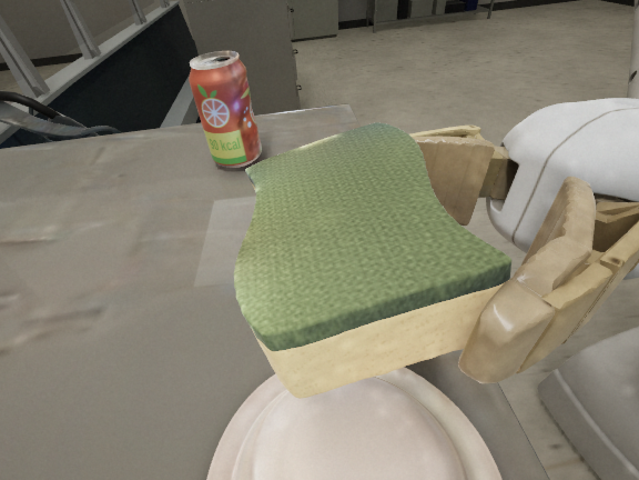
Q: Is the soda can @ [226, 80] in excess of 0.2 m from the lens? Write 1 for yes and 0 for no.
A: 1
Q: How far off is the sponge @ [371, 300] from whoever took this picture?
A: The range from the camera to the sponge @ [371, 300] is 0.091 m.
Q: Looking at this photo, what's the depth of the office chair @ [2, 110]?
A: Measured from the camera, the office chair @ [2, 110] is 0.763 m away.
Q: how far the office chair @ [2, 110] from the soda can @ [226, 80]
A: From the office chair @ [2, 110] to the soda can @ [226, 80] it is 0.777 m.
